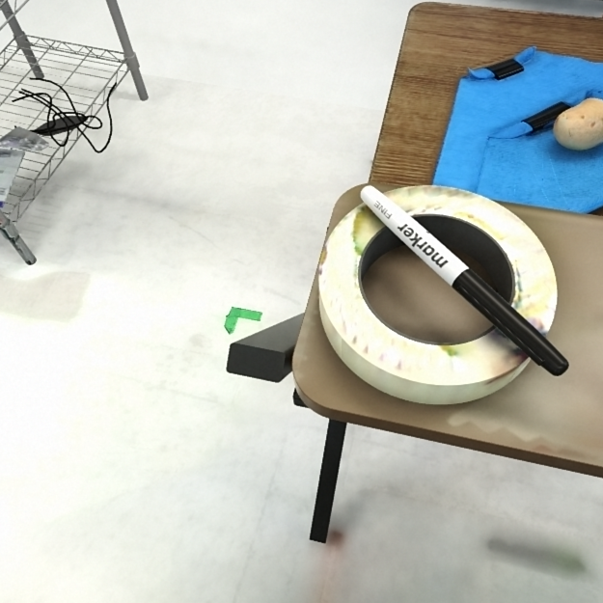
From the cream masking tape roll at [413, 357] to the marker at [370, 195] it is 9.0 cm.
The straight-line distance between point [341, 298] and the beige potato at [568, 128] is 33.0 cm.
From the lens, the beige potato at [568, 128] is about 50.4 cm away.
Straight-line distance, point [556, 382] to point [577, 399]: 1.2 cm.
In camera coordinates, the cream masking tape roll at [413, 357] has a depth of 27.2 cm.
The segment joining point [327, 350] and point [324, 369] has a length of 1.0 cm.
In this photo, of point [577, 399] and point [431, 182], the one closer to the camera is point [577, 399].
